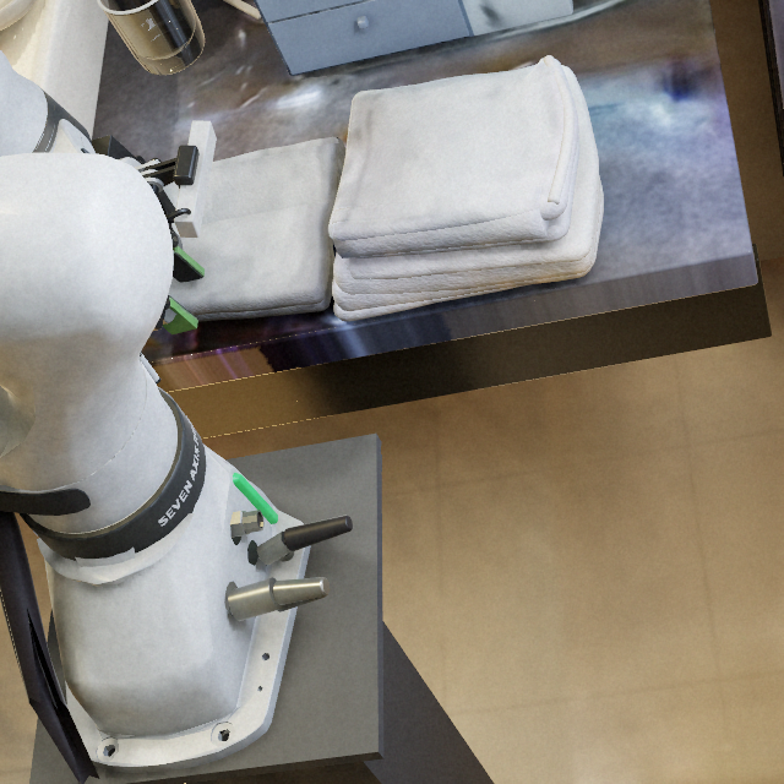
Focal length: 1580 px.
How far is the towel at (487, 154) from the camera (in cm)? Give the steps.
Physical span ≈ 18.0 cm
Edges: (343, 169), (579, 145)
Span in the image = √((579 - 343)² + (169 - 145)²) = 237 px
Distance from the camera = focal length × physical span / span in the image = 1580 × 18.0 / 237 = 120.0 cm
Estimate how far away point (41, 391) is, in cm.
82.6
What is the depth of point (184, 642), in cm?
97.6
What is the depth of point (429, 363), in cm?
127.1
